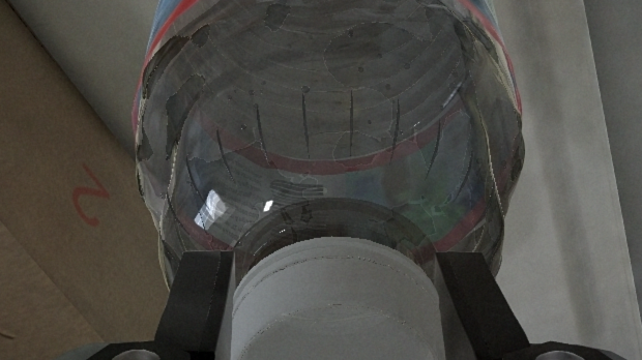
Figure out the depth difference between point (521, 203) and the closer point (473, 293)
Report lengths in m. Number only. 0.229
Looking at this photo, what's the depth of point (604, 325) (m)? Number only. 0.399
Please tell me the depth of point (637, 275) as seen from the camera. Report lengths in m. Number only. 0.439
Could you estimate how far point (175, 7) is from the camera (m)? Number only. 0.187
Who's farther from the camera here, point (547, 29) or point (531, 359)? point (547, 29)
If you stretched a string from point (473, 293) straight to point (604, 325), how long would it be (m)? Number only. 0.270
